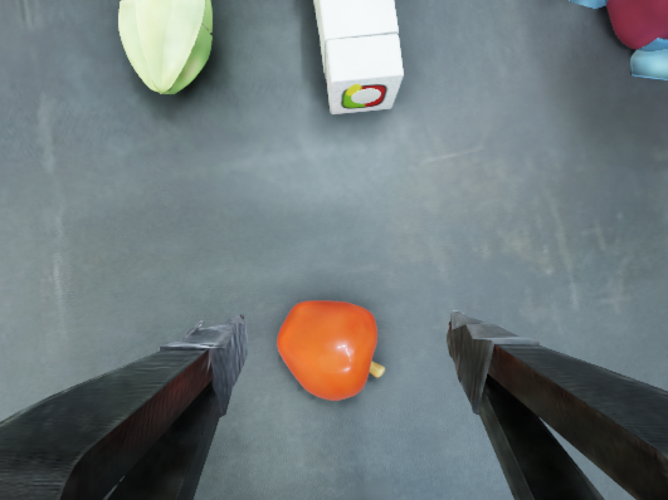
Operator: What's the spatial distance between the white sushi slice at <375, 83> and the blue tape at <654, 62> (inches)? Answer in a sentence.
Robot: Going straight from the white sushi slice at <375, 83> to the blue tape at <654, 62> covers 7.1 inches.
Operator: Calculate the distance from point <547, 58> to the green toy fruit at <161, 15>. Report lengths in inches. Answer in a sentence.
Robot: The distance separating point <547, 58> and the green toy fruit at <161, 15> is roughly 8.7 inches.
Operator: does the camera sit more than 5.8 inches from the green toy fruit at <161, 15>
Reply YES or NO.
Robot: YES.
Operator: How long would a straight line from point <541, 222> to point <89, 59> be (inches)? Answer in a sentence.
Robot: The segment joining point <541, 222> and point <89, 59> has a length of 11.1 inches.
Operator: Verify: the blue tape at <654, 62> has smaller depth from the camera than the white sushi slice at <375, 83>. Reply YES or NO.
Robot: NO.
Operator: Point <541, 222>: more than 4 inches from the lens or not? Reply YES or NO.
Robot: YES.
